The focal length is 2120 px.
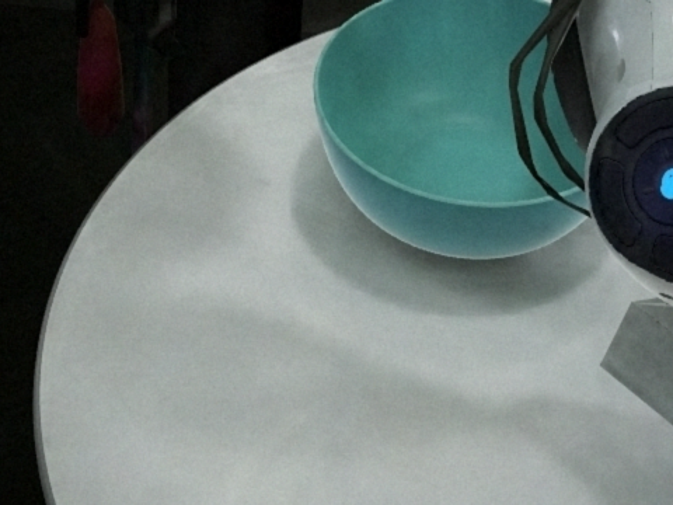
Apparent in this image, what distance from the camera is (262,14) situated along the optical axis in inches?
54.12

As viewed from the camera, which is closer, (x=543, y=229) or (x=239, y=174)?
(x=543, y=229)

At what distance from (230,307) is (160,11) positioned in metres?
0.204

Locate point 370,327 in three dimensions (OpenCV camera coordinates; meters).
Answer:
(0.017, 0.037, 1.056)

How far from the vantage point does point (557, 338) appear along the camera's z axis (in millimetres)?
1057

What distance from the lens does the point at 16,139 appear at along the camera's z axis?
2.174m

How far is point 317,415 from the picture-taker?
1.014 metres

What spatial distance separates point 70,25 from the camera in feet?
7.569

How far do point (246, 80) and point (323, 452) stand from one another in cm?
27.0

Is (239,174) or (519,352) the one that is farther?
(239,174)

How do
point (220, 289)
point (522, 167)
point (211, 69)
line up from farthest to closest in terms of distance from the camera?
point (211, 69)
point (522, 167)
point (220, 289)

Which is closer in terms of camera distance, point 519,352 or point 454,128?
point 519,352

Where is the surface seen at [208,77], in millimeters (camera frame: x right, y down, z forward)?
(-84, -114, 1387)

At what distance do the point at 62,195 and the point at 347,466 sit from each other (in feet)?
3.841

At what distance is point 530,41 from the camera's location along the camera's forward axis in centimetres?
80.7

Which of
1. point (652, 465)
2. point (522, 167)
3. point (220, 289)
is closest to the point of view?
point (652, 465)

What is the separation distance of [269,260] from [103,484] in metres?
0.167

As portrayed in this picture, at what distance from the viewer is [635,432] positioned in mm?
1017

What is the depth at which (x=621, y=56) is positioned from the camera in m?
0.794

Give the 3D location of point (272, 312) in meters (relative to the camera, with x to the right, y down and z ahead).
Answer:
(-0.032, 0.030, 1.060)

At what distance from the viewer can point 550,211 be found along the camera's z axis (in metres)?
1.037

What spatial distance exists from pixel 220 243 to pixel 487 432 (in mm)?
179

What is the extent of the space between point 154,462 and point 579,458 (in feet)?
0.659
